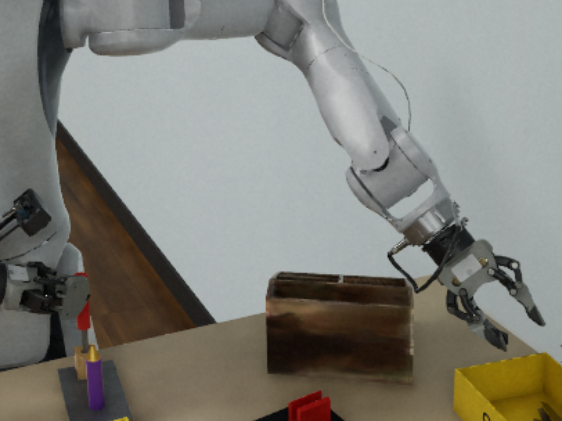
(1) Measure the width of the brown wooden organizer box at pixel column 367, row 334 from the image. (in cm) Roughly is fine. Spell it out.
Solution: Twenty centimetres.
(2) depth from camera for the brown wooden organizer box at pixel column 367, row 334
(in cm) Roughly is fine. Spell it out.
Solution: One hundred twenty-six centimetres.
